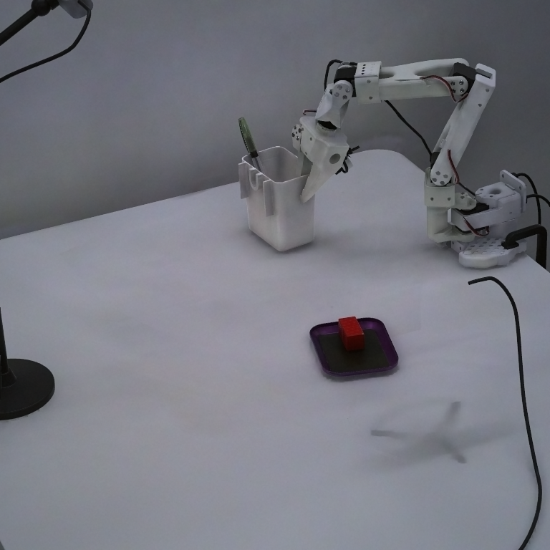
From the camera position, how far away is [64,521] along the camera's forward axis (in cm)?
170.5

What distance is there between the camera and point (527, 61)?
8.222 ft

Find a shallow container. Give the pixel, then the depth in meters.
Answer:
(336,356), 1.944 meters

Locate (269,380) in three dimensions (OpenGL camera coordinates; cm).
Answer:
(-0.6, -11.7, -190.9)

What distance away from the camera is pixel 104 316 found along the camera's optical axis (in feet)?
6.688

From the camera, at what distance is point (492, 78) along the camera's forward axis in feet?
6.608

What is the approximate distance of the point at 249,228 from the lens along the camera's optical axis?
2213 millimetres

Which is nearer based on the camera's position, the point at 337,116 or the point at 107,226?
the point at 337,116

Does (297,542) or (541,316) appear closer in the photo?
(297,542)

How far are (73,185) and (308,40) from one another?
14.68 inches

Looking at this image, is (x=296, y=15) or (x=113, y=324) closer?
(x=113, y=324)

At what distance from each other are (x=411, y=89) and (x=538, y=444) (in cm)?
46.5

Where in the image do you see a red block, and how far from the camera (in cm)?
(354, 337), 194.3 cm

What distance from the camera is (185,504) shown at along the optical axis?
172.2 cm

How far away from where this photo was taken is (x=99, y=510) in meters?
1.719

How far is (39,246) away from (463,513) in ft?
2.447

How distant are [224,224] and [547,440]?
60.4cm

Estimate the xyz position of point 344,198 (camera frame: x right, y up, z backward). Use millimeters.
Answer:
(92, 102, -2277)

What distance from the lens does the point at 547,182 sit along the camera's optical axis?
8.615 ft
